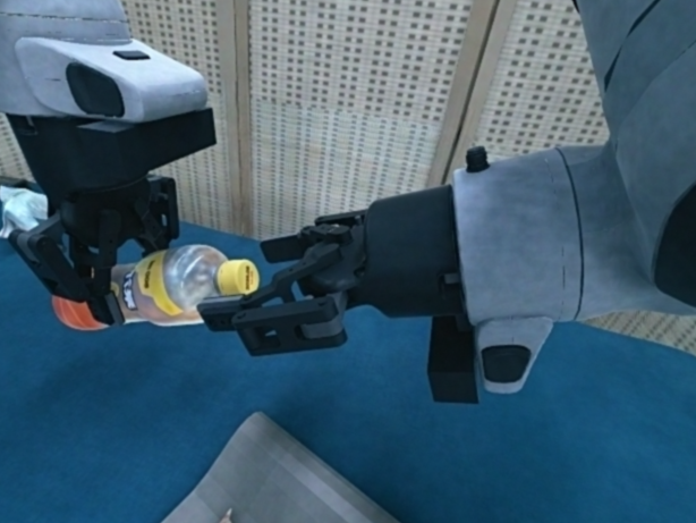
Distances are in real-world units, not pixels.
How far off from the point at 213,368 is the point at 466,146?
2.138 ft

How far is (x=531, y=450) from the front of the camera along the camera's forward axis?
37.0 centimetres

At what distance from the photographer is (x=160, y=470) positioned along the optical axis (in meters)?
0.290

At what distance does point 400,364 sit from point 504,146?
0.559 meters

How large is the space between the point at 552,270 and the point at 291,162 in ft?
2.572

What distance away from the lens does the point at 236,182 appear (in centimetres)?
91.9

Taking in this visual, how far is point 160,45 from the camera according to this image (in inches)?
32.08

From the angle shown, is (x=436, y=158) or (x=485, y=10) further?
(x=436, y=158)

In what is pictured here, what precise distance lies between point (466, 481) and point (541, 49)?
728mm

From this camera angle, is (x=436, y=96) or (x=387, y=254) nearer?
(x=387, y=254)

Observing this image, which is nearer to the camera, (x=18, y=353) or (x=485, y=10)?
(x=18, y=353)

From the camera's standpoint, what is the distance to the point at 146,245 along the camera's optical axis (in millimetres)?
315

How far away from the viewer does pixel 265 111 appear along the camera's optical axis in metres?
0.818

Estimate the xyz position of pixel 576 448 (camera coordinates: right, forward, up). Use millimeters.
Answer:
(246, 382, -204)

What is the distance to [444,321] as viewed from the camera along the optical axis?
9.20 inches

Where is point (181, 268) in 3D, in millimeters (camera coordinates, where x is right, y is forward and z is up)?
(-125, 249, -6)

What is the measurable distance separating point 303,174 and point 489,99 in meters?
0.426

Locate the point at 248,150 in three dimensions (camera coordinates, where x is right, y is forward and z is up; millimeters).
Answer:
(-253, 867, 275)

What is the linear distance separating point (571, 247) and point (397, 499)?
0.276 metres

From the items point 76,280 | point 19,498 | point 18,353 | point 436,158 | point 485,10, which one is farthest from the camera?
point 436,158

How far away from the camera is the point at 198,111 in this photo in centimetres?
23.5

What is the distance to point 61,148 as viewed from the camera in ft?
0.667

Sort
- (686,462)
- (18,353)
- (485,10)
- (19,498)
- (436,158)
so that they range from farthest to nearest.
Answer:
(436,158), (485,10), (686,462), (18,353), (19,498)
